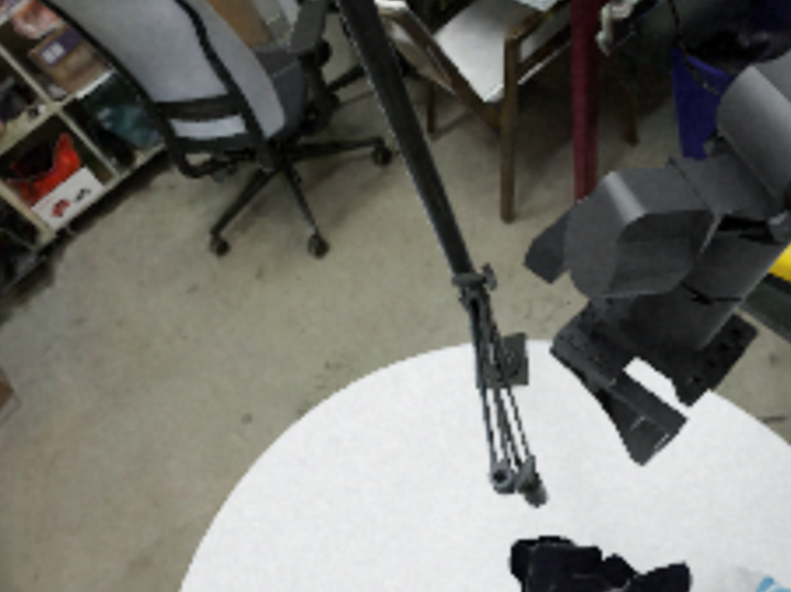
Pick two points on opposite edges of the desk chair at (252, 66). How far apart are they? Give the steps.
Real span ~ 60.4 cm
Endpoints: (159, 132), (328, 13)
Apparent span = sqrt((328 - 159)**2 + (132 - 13)**2) = 207 px
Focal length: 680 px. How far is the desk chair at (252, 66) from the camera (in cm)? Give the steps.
Depth = focal length * real span / apparent span = 680 * 60.4 / 207 = 198.4 cm
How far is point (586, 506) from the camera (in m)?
0.834
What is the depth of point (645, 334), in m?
0.453
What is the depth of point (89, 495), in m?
2.049
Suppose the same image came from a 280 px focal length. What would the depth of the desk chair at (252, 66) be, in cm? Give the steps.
Depth = focal length * real span / apparent span = 280 * 60.4 / 207 = 81.7 cm
